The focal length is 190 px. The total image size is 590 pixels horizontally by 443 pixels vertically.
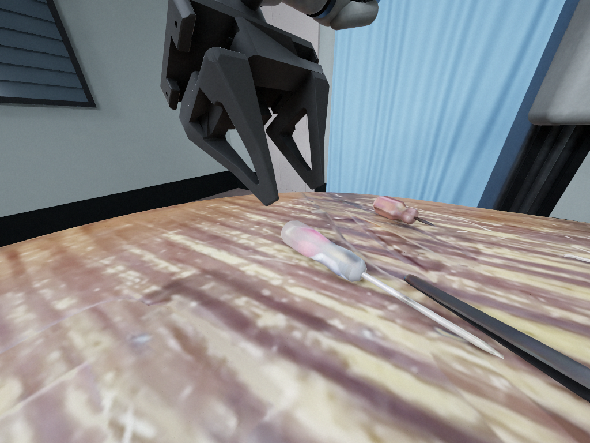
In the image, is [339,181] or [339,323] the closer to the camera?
[339,323]

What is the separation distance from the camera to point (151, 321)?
10.8cm

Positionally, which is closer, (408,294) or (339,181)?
(408,294)

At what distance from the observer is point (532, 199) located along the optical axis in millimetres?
439

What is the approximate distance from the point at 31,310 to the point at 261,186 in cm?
15.9

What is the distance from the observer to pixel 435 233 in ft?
0.628

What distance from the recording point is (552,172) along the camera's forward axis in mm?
418

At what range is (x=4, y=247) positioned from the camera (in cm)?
18.1

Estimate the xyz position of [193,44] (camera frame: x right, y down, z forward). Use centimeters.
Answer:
(-5.6, -9.8, 10.6)

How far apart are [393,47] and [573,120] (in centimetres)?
150.5

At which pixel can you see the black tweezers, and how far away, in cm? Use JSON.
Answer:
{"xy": [568, 377], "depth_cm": 8.0}

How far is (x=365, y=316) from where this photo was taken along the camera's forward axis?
0.357 ft

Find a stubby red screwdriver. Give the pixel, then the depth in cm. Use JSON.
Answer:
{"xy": [386, 208], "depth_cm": 21.7}

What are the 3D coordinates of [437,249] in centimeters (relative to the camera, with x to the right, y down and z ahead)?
(12.4, 2.4, 16.6)

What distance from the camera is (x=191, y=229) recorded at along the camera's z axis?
0.207 meters

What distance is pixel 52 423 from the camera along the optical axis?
7.1 cm

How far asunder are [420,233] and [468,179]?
1.655 metres

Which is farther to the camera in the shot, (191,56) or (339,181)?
(339,181)
